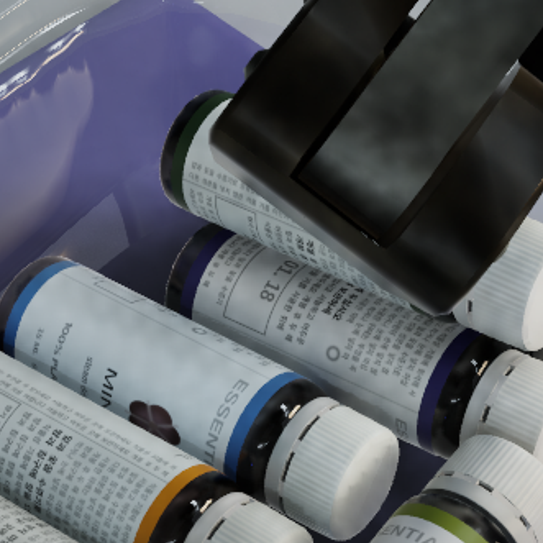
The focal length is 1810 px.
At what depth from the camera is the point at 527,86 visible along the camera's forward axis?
16.1 centimetres

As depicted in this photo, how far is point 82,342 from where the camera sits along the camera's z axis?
0.324 meters

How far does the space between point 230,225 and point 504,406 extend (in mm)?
62

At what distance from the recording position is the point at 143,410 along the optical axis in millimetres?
317

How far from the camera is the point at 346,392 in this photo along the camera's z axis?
0.318 metres

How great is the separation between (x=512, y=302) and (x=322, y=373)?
1.61 inches

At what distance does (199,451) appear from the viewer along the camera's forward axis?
1.024 feet

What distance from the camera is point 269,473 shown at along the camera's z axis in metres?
0.305

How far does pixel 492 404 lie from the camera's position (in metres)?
0.304

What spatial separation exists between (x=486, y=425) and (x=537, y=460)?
1.3cm

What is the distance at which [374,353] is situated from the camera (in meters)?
0.314

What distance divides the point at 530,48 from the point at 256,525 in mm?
119

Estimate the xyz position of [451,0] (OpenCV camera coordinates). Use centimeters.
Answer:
(1.6, -2.3, 15.5)

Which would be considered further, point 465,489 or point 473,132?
point 465,489

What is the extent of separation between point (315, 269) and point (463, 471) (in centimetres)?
5.2

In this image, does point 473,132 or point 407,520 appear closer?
point 473,132

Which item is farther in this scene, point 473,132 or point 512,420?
point 512,420

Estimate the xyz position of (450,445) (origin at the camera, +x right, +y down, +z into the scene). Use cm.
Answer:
(3.1, 3.0, 31.1)

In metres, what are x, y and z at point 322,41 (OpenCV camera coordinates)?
(0.004, -0.020, 0.156)

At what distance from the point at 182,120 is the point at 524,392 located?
8.1cm

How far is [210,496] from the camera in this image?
0.298 metres
